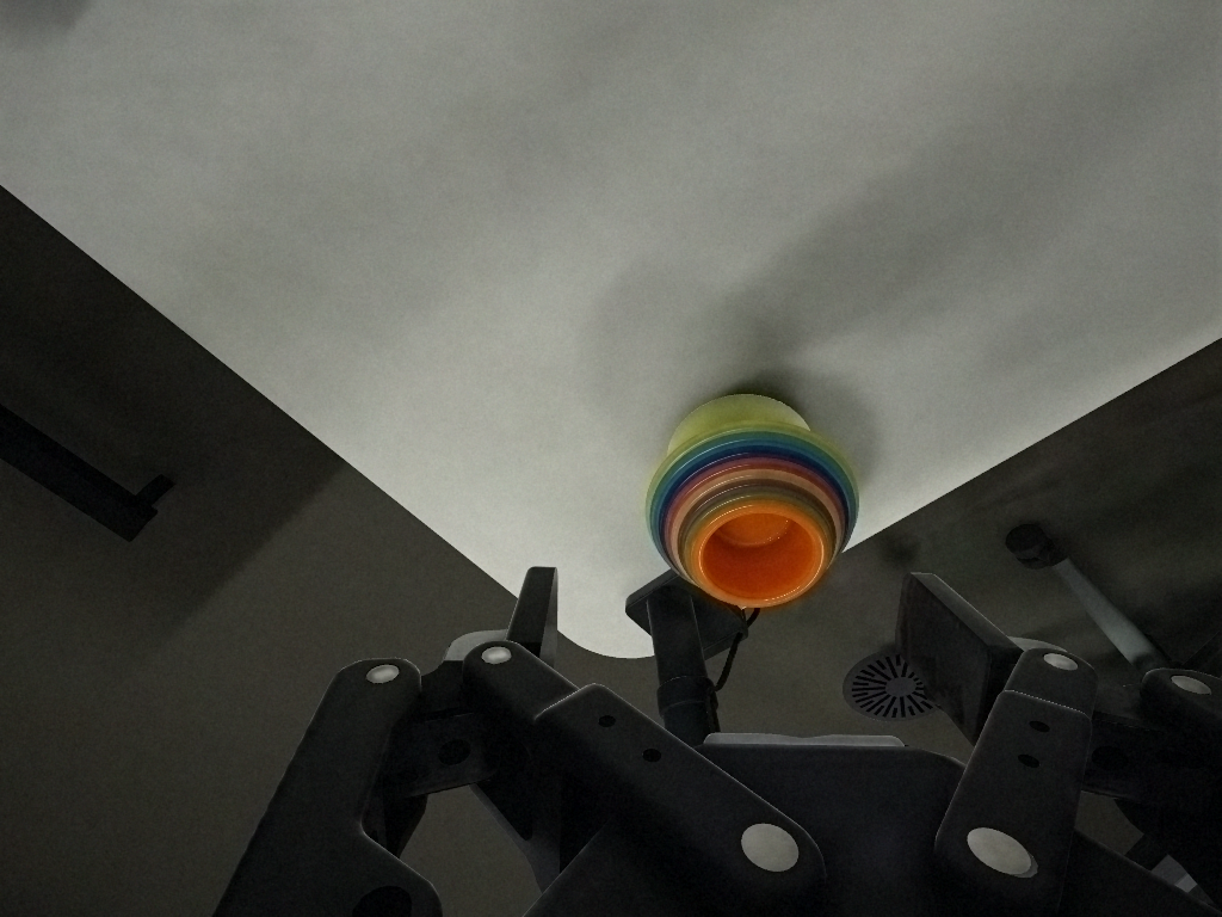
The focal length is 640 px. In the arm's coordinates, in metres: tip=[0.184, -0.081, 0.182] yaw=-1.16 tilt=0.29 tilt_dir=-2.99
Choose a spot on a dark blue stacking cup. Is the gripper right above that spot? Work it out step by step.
Dark blue stacking cup: pixel (707, 461)
Spot straight below the gripper: (699, 381)
Error right in the picture ≈ 0.001 m
Error up in the picture ≈ -0.008 m
Picture right, in the arm's axes = (cos(yaw), sin(yaw)) = (cos(-1.16), sin(-1.16)) = (0.399, -0.917)
Picture up, in the arm's axes = (-sin(yaw), cos(yaw)) = (0.917, 0.399)
Move = error right × picture right + error up × picture up = 0.001 × (0.399, -0.917) + (-0.008) × (0.917, 0.399) = (-0.007, -0.004) m
New position = tip + move = (0.184, -0.081) + (-0.007, -0.004) = (0.177, -0.085) m
Length of the move = √((-0.007)² + (-0.004)²) = 0.008 m
Lined up (within 0.02 m)? 0.008 < 0.02, so yes
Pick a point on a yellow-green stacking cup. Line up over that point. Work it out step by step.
Yellow-green stacking cup: pixel (735, 413)
Spot straight below the gripper: (699, 381)
Error right in the picture ≈ 0.015 m
Error up in the picture ≈ -0.004 m
Picture right, in the arm's axes = (cos(yaw), sin(yaw)) = (cos(-1.16), sin(-1.16)) = (0.399, -0.917)
Picture up, in the arm's axes = (-sin(yaw), cos(yaw)) = (0.917, 0.399)
Move = error right × picture right + error up × picture up = 0.015 × (0.399, -0.917) + (-0.004) × (0.917, 0.399) = (0.002, -0.015) m
New position = tip + move = (0.184, -0.081) + (0.002, -0.015) = (0.186, -0.096) m
Length of the move = √(0.002² + (-0.015)²) = 0.015 m
Lined up to begin with (within 0.02 m)? 0.015 < 0.02, so yes
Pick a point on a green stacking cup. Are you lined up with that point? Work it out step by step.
Green stacking cup: pixel (763, 496)
Spot straight below the gripper: (699, 381)
Error right in the picture ≈ 0.020 m
Error up in the picture ≈ -0.011 m
Picture right, in the arm's axes = (cos(yaw), sin(yaw)) = (cos(-1.16), sin(-1.16)) = (0.399, -0.917)
Picture up, in the arm's axes = (-sin(yaw), cos(yaw)) = (0.917, 0.399)
Move = error right × picture right + error up × picture up = 0.020 × (0.399, -0.917) + (-0.011) × (0.917, 0.399) = (-0.002, -0.023) m
New position = tip + move = (0.184, -0.081) + (-0.002, -0.023) = (0.182, -0.104) m
Length of the move = √((-0.002)² + (-0.023)²) = 0.023 m
Lined up (within 0.02 m)? 0.023 ≥ 0.02, so no
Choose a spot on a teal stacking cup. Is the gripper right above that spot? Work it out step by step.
Teal stacking cup: pixel (800, 443)
Spot straight below the gripper: (699, 381)
Error right in the picture ≈ 0.035 m
Error up in the picture ≈ 0.000 m
Picture right, in the arm's axes = (cos(yaw), sin(yaw)) = (cos(-1.16), sin(-1.16)) = (0.399, -0.917)
Picture up, in the arm's axes = (-sin(yaw), cos(yaw)) = (0.917, 0.399)
Move = error right × picture right + error up × picture up = 0.035 × (0.399, -0.917) + 0.000 × (0.917, 0.399) = (0.014, -0.032) m
New position = tip + move = (0.184, -0.081) + (0.014, -0.032) = (0.198, -0.113) m
Length of the move = √(0.014² + (-0.032)²) = 0.035 m
Lined up (within 0.02 m)? 0.035 ≥ 0.02, so no
